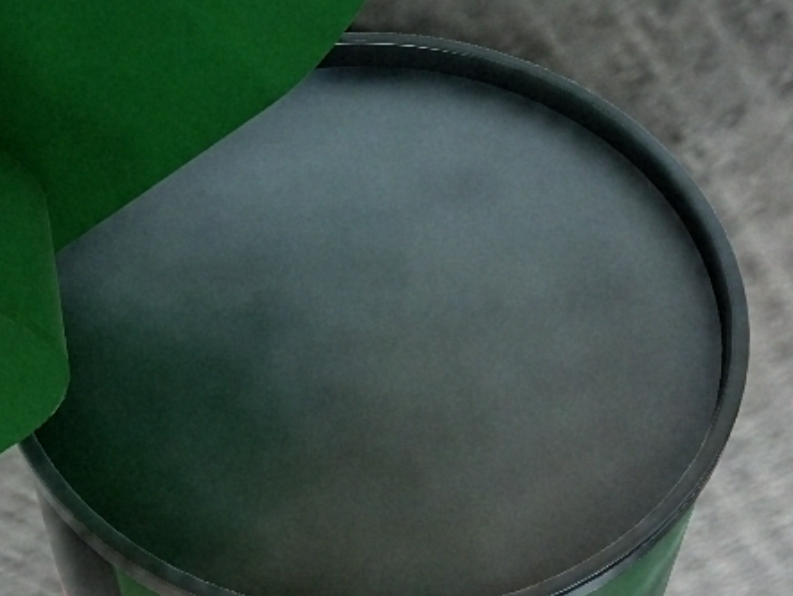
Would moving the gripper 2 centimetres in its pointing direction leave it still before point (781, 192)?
Yes

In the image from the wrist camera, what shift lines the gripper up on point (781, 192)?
Right: 5.2 centimetres; up: 1.9 centimetres

